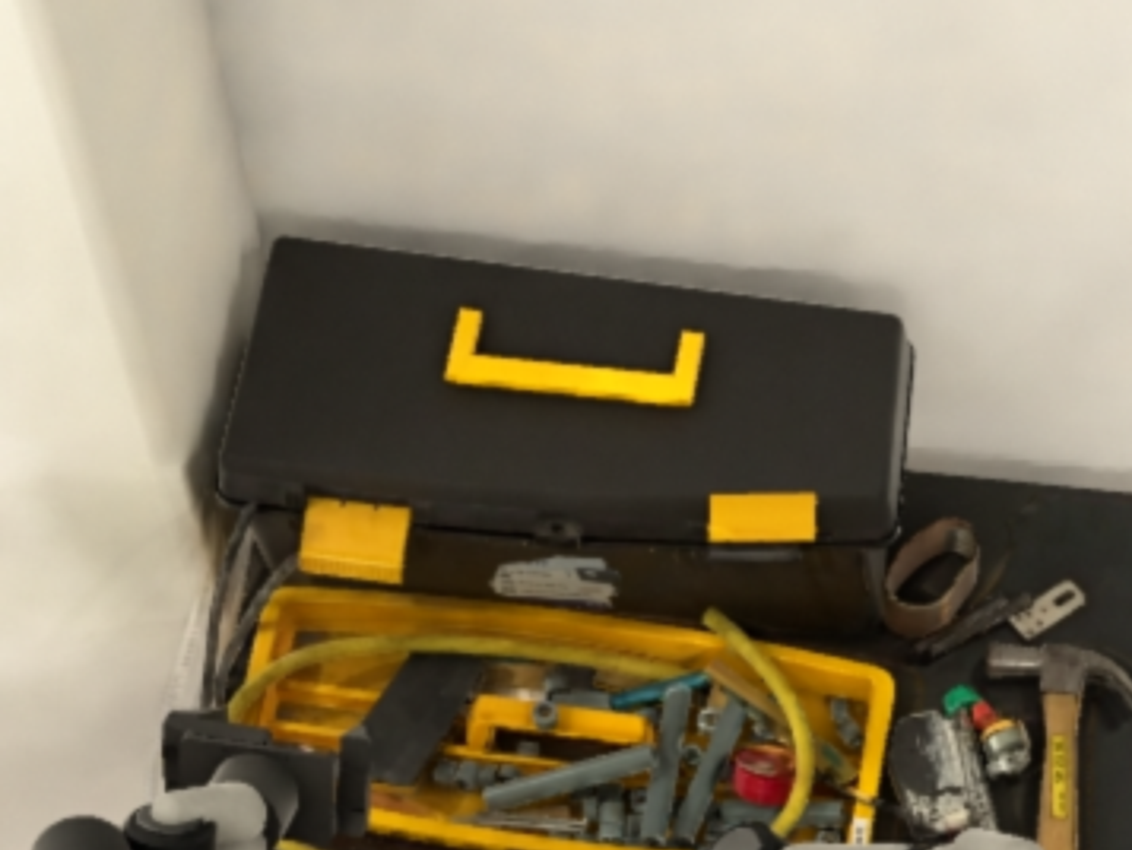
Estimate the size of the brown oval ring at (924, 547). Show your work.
Real size ≈ 10.4 cm
Opposite edges: (894, 628), (969, 523)
Size in the image = sqrt((969 - 894)^2 + (628 - 523)^2) = 129 px
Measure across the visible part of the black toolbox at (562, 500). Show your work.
Real size ≈ 51.3 cm
Opposite edges: (219, 468), (900, 532)
Size in the image = sqrt((900 - 219)^2 + (532 - 468)^2) = 684 px
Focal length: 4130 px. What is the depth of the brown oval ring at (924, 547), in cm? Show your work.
Depth = focal length * real size / size in the image = 4130 * 10.4 / 129 = 333.0 cm
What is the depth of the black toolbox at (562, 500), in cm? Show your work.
Depth = focal length * real size / size in the image = 4130 * 51.3 / 684 = 309.8 cm
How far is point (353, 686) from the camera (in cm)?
328.1
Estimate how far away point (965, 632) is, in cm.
331.5
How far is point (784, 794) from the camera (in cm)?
320.9
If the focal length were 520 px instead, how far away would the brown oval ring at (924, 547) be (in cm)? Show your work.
Depth = focal length * real size / size in the image = 520 * 10.4 / 129 = 41.9 cm
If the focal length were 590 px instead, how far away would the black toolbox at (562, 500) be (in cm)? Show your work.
Depth = focal length * real size / size in the image = 590 * 51.3 / 684 = 44.2 cm
